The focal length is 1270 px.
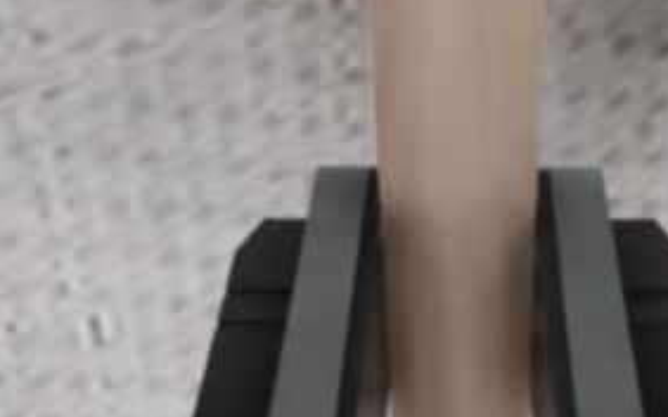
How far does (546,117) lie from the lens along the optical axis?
22.7cm

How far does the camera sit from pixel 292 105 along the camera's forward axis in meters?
0.228

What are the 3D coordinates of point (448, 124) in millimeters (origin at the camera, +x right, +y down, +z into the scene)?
(9, -7, 105)

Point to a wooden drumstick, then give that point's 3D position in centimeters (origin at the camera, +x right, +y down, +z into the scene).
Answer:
[472,347], at (1.3, 1.3, 11.9)

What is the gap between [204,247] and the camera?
248mm

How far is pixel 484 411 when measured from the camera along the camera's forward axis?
12.5 centimetres

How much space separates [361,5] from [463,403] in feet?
0.349

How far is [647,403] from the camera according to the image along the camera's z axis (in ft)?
0.329

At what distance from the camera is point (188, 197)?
241 mm

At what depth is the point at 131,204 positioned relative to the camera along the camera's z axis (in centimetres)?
24.2

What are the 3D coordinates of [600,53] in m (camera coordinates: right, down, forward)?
(0.046, -0.027, 0.219)

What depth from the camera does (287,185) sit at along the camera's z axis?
238mm
